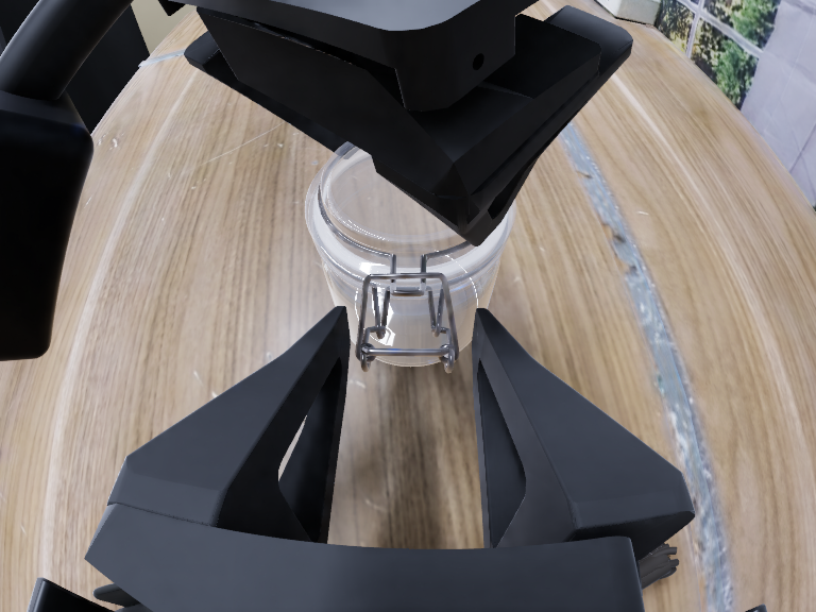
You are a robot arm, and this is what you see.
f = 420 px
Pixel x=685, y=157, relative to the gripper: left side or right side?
Right
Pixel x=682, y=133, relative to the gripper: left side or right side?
Right
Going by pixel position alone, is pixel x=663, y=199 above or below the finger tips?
Above
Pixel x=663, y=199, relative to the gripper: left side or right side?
Right
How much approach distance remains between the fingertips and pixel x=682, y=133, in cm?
About 26.2cm
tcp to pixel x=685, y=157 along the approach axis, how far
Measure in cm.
About 22.6cm
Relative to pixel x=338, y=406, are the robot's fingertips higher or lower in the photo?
Higher
